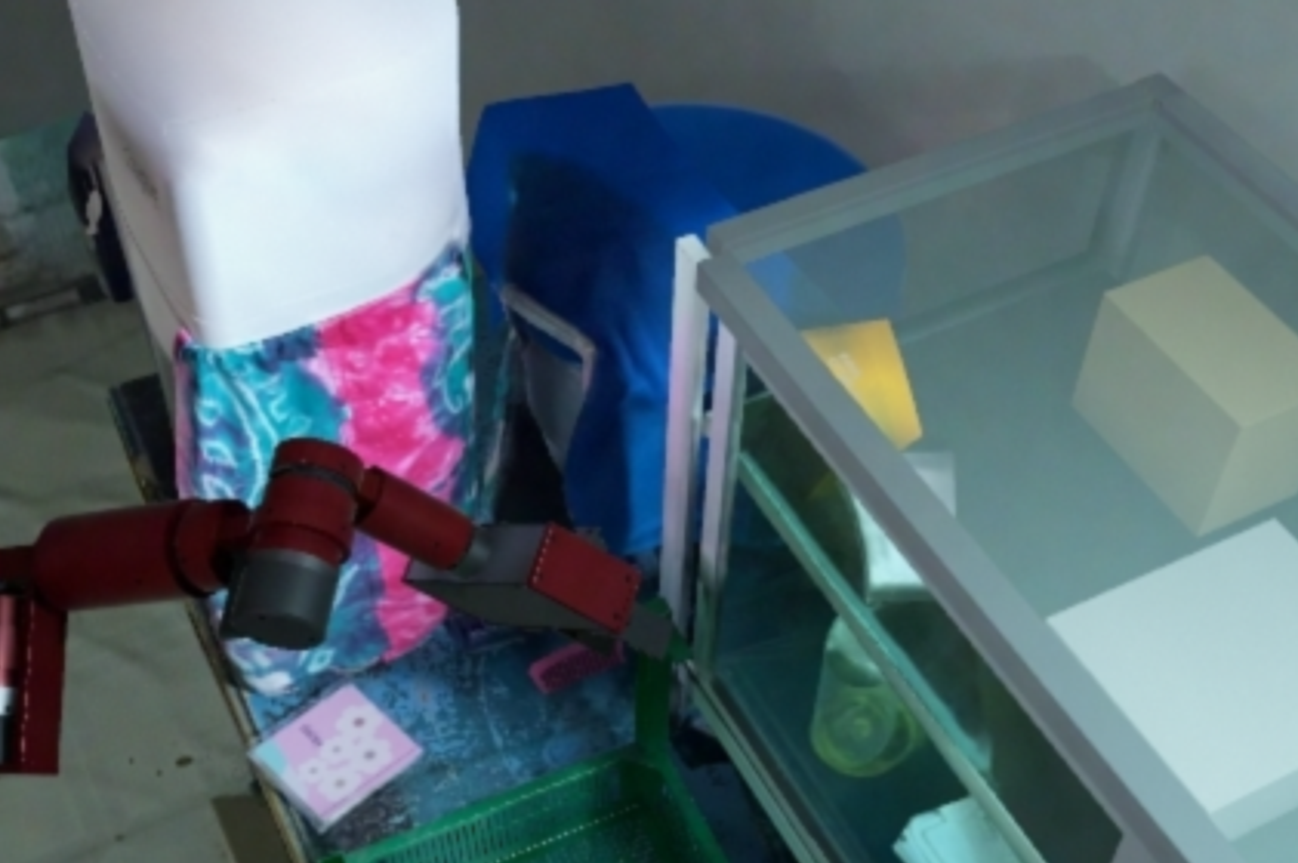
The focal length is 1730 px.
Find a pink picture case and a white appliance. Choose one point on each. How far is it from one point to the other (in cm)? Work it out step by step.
Pink picture case: pixel (325, 744), depth ≈ 147.9 cm
White appliance: pixel (235, 72), depth ≈ 111.8 cm
Gap across the image ≈ 49.4 cm
Depth gap = 147.9 − 111.8 = 36.1 cm
Straight-line distance = √(gap across the image² + depth gap²) = √(49.4² + 36.1²) = 61.2 cm
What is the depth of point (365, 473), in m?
1.08
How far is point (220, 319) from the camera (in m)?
1.20
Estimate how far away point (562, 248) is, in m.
1.40
